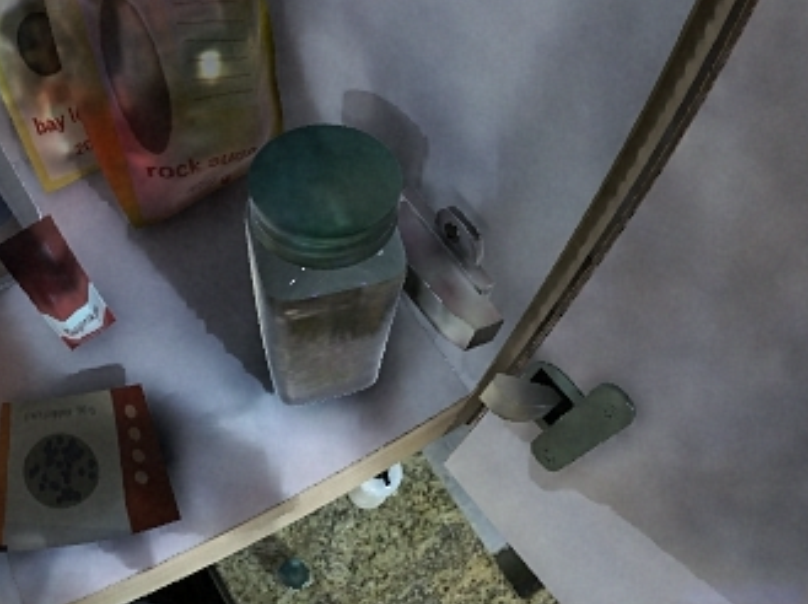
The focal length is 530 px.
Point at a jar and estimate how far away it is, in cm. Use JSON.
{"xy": [337, 190], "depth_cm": 13.7}
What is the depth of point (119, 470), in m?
0.20
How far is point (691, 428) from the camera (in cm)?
11.3
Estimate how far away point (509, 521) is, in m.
0.24
